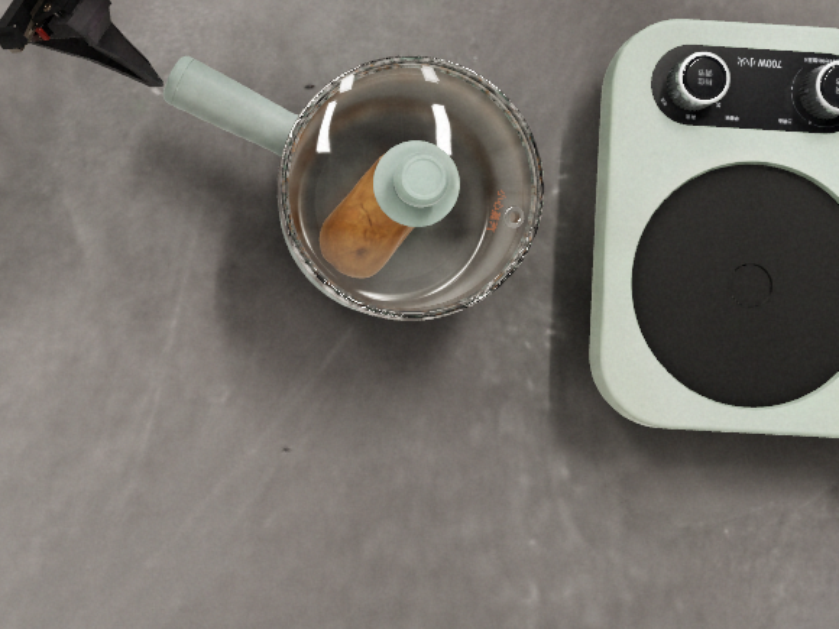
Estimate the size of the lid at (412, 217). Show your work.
Actual size: about 15.5 cm
Opposite edges: (412, 56), (412, 319)
Size in pixels = 319 - 56 = 263 px
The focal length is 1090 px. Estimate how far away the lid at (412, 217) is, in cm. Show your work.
Depth = focal length * actual size / size in pixels = 1090 * 15.5 / 263 = 64.2 cm
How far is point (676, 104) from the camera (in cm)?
68.8
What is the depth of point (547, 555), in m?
0.733
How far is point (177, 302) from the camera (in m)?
0.731
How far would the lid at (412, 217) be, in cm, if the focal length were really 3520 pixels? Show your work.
Depth = focal length * actual size / size in pixels = 3520 * 15.5 / 263 = 207.5 cm
